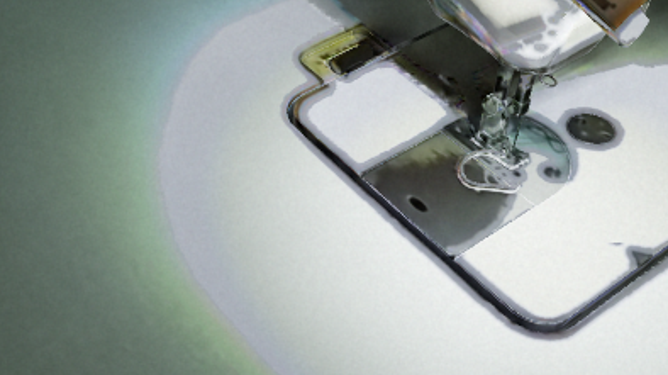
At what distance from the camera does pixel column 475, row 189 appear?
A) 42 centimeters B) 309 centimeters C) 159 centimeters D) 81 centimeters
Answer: A
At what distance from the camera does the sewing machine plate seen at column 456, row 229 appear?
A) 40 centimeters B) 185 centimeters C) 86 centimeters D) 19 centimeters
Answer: A
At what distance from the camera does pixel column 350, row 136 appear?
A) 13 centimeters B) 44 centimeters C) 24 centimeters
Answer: B
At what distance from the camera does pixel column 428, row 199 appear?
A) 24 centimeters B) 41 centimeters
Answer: B
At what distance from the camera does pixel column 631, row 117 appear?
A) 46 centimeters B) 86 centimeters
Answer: A
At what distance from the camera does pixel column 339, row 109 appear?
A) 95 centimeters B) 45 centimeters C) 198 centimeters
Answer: B
